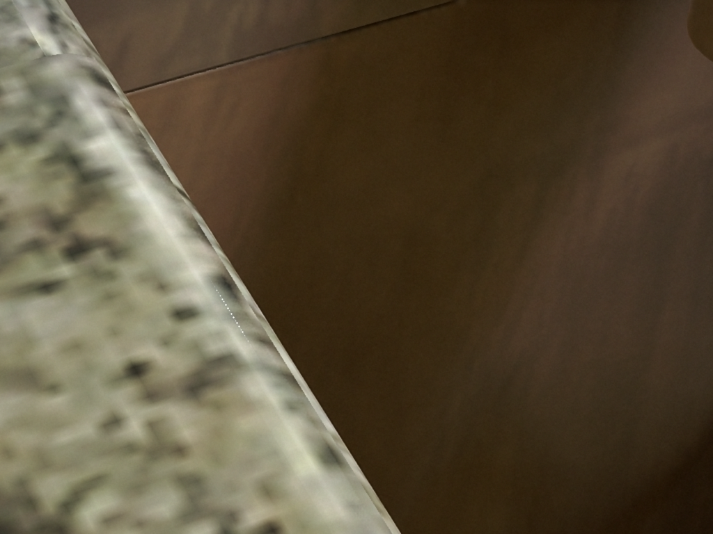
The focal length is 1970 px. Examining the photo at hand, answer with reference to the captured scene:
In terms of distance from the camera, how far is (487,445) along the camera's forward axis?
1038mm

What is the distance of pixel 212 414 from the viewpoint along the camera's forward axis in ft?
1.255

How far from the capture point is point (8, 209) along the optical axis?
42.0 centimetres

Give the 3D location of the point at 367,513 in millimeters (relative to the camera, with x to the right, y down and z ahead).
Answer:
(2, 46, 370)

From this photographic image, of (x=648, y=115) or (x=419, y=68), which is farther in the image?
(x=648, y=115)

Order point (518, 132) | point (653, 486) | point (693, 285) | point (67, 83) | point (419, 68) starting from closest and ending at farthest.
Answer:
point (67, 83)
point (419, 68)
point (518, 132)
point (693, 285)
point (653, 486)

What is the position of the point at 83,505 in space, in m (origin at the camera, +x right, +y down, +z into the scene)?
(-0.051, 0.044, 0.365)

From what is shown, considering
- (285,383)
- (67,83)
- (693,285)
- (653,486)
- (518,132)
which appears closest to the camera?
(285,383)

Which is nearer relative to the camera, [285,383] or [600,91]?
[285,383]

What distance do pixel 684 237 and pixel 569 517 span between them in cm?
21.5

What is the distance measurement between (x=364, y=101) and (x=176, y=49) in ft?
0.328

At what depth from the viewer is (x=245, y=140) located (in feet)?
2.624

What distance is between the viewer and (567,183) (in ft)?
3.012

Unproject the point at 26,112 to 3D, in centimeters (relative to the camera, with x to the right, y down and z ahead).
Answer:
(-7.4, -3.5, 44.2)

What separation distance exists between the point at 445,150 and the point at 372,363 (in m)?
0.130

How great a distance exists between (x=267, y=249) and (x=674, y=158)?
21.7 cm

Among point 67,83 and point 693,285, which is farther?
point 693,285

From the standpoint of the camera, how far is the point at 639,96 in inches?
35.40

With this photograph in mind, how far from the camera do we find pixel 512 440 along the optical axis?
1.046m

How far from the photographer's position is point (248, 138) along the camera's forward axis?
0.800m

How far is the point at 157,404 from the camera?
1.258ft

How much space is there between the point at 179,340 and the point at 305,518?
5.1 centimetres

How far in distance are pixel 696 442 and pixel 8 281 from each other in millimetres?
789
